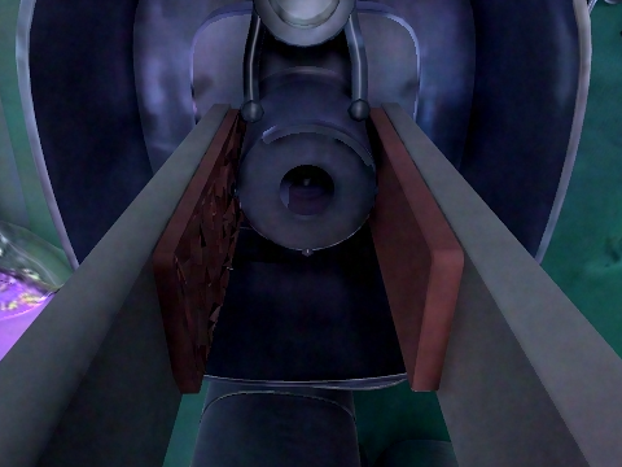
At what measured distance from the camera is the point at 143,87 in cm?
10.3

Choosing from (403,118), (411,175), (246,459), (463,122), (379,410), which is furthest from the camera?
(379,410)

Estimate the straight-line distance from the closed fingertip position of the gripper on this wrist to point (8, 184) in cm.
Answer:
18.9

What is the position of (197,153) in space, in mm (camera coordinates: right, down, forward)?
(-16, -11, 65)

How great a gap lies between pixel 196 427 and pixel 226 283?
10.64 inches

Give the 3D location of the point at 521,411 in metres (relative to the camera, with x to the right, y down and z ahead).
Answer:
(0.015, 0.013, 0.032)

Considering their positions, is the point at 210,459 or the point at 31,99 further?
the point at 210,459

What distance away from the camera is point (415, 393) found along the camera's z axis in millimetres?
285

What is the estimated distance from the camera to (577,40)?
0.060 m

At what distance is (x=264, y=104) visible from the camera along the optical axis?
0.085m

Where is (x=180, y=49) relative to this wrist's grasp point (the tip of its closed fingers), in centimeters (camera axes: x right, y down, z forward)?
(-2.7, -2.3, 0.5)

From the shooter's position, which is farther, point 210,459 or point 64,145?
point 210,459

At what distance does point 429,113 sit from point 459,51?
15 mm

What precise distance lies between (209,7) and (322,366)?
79 mm

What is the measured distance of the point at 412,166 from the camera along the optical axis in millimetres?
62

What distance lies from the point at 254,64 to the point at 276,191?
2.1cm

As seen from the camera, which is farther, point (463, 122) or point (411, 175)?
point (463, 122)

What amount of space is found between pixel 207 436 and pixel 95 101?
167mm

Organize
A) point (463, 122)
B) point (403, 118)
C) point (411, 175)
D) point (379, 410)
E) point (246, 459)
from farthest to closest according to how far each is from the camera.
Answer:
point (379, 410)
point (246, 459)
point (463, 122)
point (403, 118)
point (411, 175)

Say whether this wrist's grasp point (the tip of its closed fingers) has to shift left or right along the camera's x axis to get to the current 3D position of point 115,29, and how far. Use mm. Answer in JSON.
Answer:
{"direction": "left", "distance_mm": 37}

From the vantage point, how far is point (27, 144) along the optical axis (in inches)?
7.89

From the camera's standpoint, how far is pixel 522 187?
8.2 cm

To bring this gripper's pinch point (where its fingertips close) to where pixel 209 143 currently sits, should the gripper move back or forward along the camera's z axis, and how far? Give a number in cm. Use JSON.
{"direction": "back", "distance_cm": 2.5}

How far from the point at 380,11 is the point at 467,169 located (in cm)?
4.3

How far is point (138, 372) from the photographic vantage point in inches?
1.54

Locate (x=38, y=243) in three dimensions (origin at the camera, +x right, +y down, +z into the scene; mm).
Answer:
(-131, 5, 218)

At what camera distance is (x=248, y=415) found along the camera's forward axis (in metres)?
0.207
